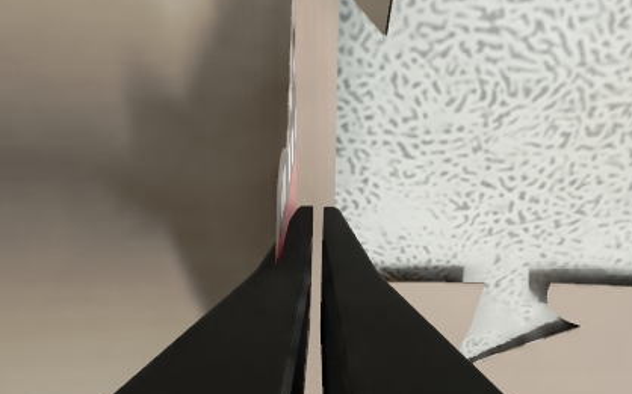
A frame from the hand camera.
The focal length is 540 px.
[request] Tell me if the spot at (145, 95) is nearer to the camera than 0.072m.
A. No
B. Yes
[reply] A
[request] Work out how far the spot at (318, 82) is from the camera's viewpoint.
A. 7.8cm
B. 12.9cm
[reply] B
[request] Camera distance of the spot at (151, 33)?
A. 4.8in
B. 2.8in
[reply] A
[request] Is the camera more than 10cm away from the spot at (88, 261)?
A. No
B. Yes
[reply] B
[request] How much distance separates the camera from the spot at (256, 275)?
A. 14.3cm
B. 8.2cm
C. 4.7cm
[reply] B
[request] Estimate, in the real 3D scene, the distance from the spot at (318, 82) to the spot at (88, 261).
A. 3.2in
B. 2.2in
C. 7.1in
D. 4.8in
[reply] A
